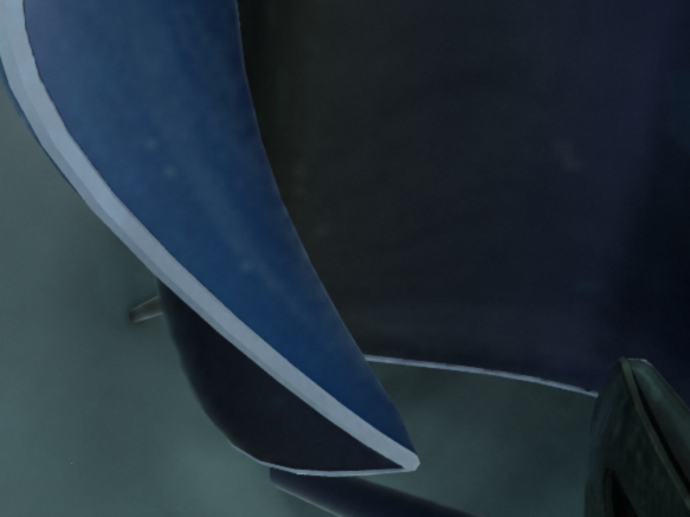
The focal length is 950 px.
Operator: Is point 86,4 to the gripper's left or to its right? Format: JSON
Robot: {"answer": "left"}
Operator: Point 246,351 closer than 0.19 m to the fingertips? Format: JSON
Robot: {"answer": true}
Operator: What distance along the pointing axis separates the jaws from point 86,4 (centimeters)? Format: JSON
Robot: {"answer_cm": 10.1}
